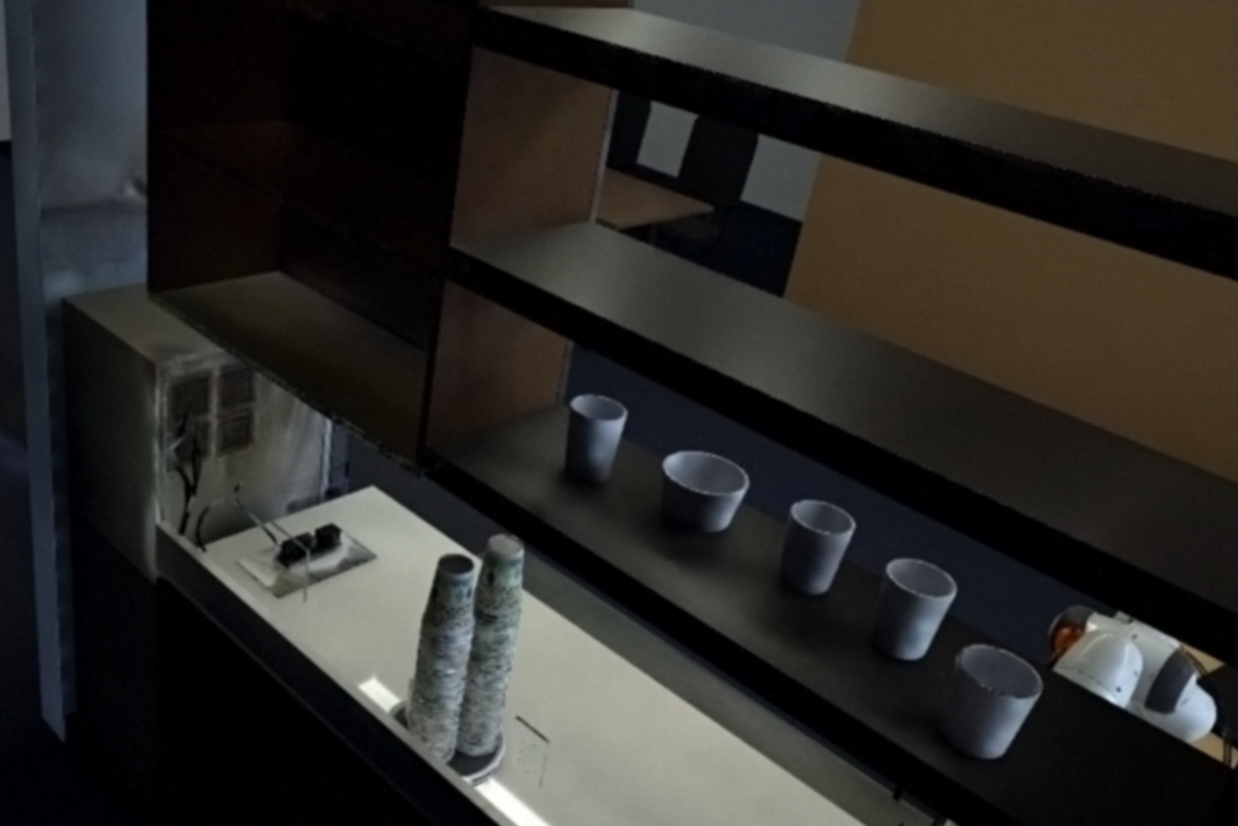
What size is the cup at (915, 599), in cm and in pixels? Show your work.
Physical size ≈ 12.2 cm
Edges: (901, 658), (925, 562)
Apparent size = √((925 − 901)² + (658 − 562)²) = 99 px
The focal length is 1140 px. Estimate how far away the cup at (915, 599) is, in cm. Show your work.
Distance = focal length × physical size / apparent size = 1140 × 12.2 / 99 = 140.5 cm
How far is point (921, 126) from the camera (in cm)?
110.0
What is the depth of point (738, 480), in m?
1.648
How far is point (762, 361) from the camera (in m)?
1.363
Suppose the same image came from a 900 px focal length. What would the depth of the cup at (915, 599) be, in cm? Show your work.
Distance = focal length × physical size / apparent size = 900 × 12.2 / 99 = 110.9 cm
